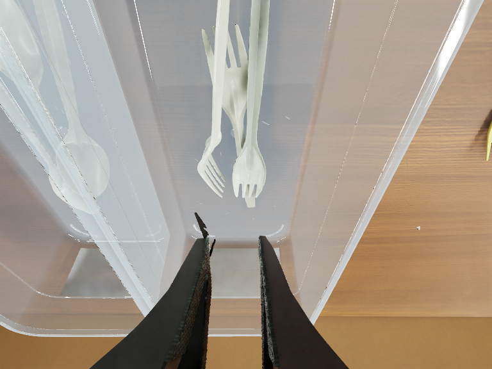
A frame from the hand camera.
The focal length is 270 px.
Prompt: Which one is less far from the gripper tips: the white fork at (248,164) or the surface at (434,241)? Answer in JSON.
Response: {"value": "white fork at (248,164)"}

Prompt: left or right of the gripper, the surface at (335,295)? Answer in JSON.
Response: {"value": "right"}

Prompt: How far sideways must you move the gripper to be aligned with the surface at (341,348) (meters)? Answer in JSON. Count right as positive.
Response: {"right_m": 0.163}

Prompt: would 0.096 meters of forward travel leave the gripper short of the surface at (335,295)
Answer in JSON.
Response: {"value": true}

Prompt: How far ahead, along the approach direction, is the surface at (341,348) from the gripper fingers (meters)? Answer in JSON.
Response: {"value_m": 0.092}

